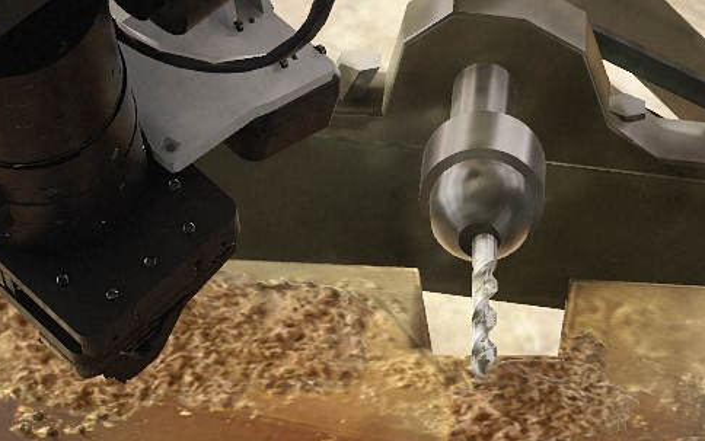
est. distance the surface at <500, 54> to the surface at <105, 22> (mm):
689
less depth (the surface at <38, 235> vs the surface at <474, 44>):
surface at <38, 235>
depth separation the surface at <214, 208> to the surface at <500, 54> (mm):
596
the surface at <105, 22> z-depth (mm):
985
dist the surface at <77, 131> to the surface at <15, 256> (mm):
71
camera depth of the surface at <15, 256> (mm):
1059
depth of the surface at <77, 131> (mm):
1003
